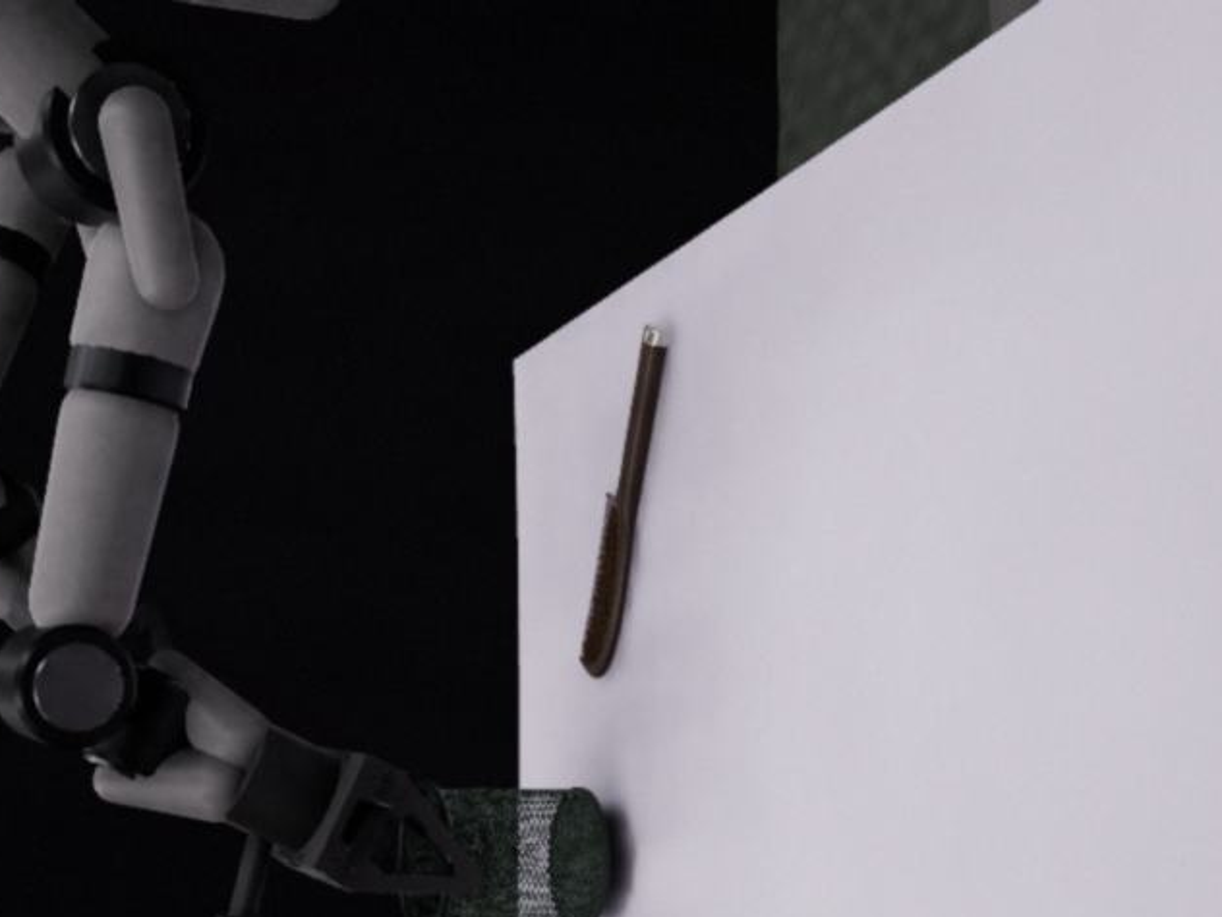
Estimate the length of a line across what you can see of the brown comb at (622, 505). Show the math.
True size ≈ 21.3 cm
Edge pixels: (594, 678), (652, 323)
Size in pixels = sqrt((652 - 594)^2 + (678 - 323)^2) = 360 px
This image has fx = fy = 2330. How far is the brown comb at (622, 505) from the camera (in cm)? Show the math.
Distance = focal length * true size / size in pixels = 2330 * 21.3 / 360 = 137.9 cm
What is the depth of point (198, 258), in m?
1.193
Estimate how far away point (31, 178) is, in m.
1.202
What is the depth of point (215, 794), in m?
1.213
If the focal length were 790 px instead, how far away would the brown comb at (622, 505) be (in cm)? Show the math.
Distance = focal length * true size / size in pixels = 790 * 21.3 / 360 = 46.7 cm
